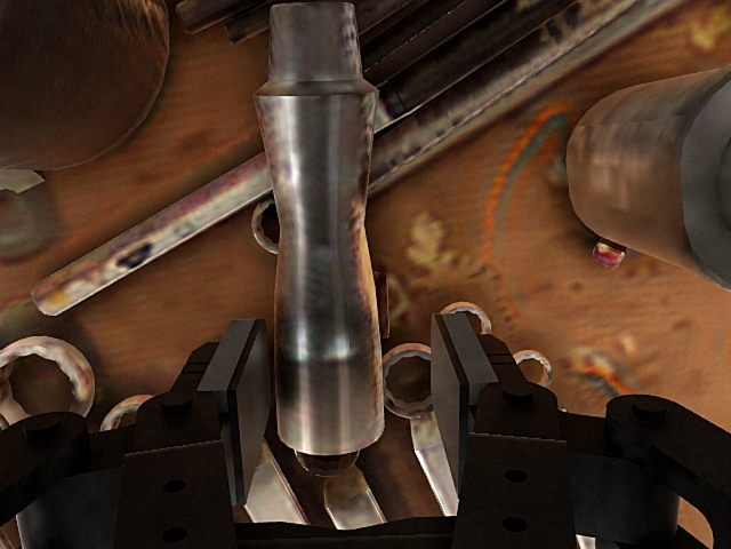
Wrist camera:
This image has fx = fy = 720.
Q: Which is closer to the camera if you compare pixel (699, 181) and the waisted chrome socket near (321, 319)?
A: pixel (699, 181)
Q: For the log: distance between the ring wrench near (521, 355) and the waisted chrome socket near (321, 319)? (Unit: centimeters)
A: 5.3
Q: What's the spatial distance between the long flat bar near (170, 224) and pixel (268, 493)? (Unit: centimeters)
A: 6.6
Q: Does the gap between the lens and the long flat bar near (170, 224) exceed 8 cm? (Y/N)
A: Y
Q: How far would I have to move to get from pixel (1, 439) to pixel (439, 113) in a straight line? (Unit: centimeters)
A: 10.9
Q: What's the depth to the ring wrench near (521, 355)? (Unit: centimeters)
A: 17.0
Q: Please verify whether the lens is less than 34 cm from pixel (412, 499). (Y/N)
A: Y
